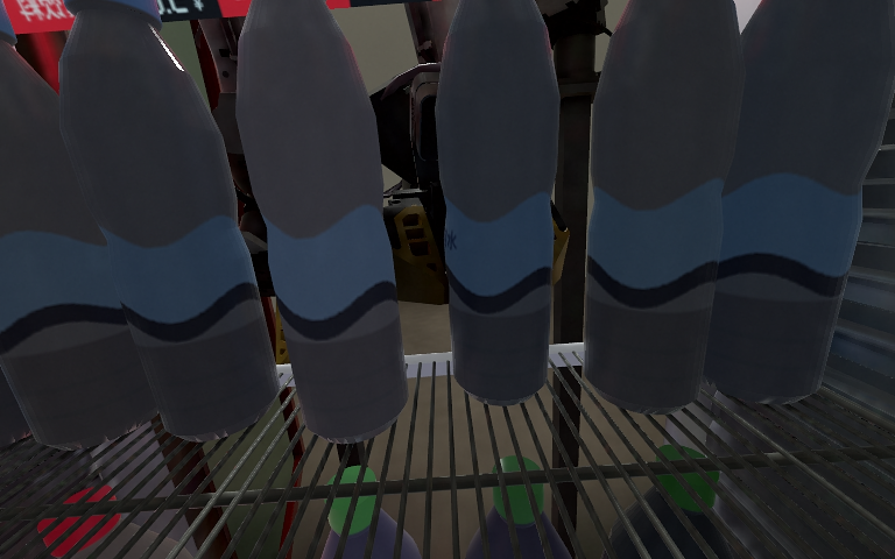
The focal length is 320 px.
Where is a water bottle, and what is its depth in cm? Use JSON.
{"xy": [483, 234], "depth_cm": 14.3}
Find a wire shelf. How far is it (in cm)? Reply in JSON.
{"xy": [40, 514], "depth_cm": 13.3}
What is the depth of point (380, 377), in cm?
15.1
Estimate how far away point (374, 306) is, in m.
0.14
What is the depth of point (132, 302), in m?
0.14
